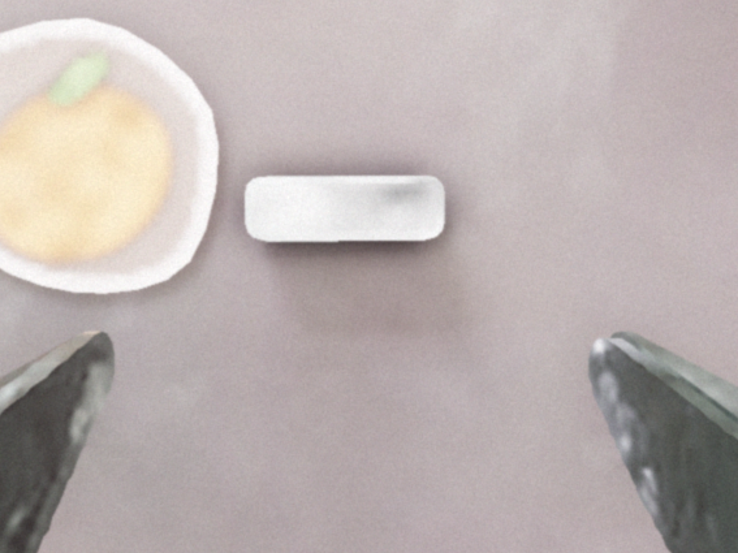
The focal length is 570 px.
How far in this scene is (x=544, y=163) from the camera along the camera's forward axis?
0.413 ft

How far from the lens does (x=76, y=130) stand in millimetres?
120

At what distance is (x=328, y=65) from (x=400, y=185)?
0.03 meters

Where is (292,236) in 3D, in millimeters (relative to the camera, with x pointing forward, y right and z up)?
(113, -15, 8)

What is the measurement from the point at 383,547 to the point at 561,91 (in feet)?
0.35

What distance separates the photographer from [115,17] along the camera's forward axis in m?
0.12

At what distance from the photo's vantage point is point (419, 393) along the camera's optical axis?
0.413 ft

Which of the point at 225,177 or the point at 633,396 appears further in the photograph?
the point at 225,177

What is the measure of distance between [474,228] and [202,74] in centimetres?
6.7

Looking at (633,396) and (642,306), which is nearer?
(633,396)

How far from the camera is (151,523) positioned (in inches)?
4.90

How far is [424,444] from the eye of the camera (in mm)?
126

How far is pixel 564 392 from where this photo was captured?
127 millimetres

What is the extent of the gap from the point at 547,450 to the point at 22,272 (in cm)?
12.1

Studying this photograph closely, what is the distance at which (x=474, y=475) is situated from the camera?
0.416 ft

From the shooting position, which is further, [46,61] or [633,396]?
[46,61]

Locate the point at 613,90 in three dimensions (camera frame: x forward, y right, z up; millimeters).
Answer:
(126, 52, 40)
